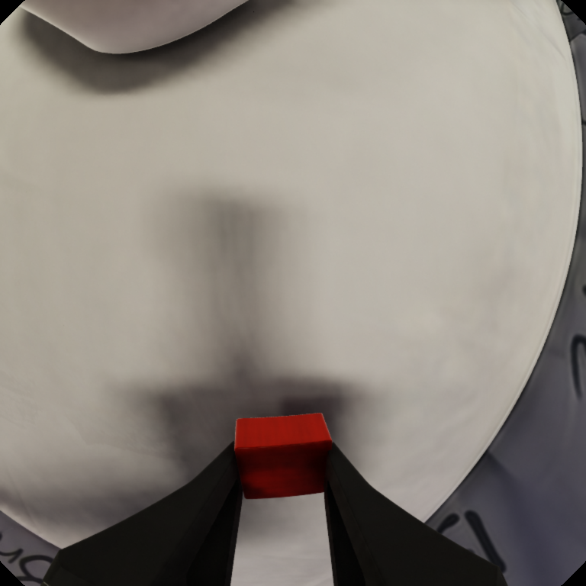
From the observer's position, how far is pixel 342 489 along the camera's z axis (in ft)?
0.181

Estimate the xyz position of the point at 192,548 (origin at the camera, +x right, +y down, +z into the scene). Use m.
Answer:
(-0.021, 0.053, 0.036)

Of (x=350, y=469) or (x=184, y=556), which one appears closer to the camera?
(x=184, y=556)

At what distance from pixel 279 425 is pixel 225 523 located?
0.040m

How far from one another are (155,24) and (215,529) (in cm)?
16.7

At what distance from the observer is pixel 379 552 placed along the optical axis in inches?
1.22

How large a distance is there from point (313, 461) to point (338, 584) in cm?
4.5

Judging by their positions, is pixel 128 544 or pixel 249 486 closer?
pixel 128 544

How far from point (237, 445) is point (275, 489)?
0.089 ft

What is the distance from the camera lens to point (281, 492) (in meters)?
0.083

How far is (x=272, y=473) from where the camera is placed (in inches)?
3.13

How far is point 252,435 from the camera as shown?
81mm

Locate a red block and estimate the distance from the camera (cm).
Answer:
(278, 465), 7.9 cm

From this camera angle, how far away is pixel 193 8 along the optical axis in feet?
0.168

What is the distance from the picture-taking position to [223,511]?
0.068m

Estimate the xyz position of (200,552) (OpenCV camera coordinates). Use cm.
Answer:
(-2.9, 8.1, 5.4)

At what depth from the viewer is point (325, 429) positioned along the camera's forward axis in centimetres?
8.3
